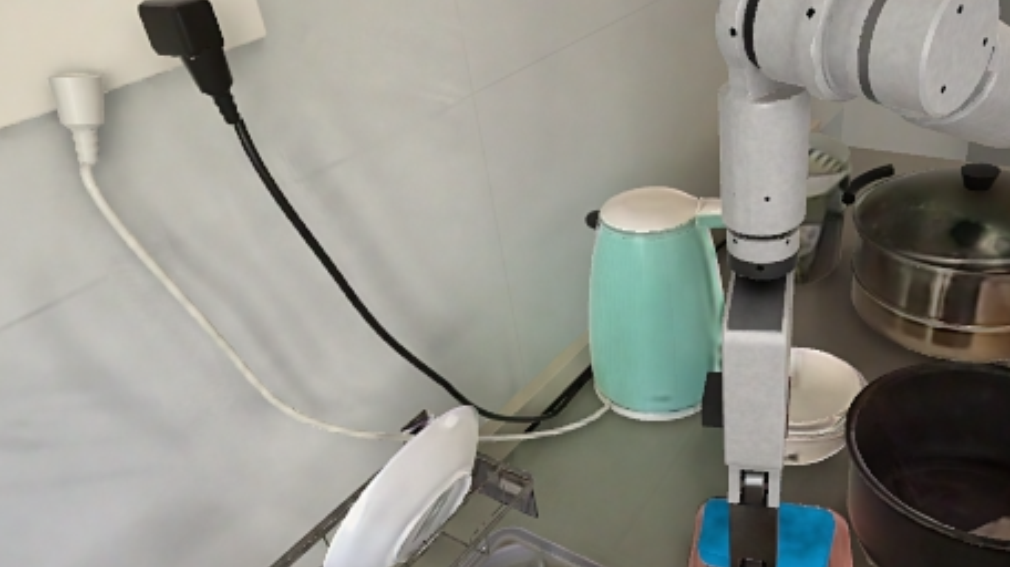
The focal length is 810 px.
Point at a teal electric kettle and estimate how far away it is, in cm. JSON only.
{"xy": [663, 302], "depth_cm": 86.0}
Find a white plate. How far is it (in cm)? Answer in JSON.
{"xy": [446, 446], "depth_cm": 65.0}
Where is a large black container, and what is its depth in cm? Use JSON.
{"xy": [924, 437], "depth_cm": 83.5}
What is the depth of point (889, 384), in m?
0.783
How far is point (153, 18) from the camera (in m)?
0.482
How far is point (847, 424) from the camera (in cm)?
73.5
